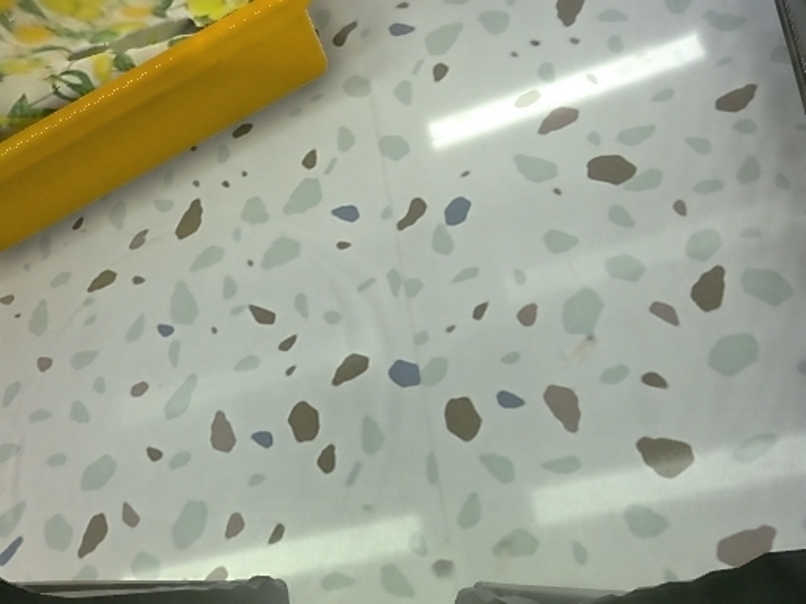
to point at the yellow plastic tray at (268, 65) how must the gripper move in left right and up down
(in cm) Use signs: + is right and down.
=> -6.7, -6.3
How far is point (661, 431) displaced sideways from the gripper fingers? (in cm) Use signs: + is right.
=> +10.1
Is point (221, 312) less than 20 centimetres from where the fingers end? True or false?
=> False
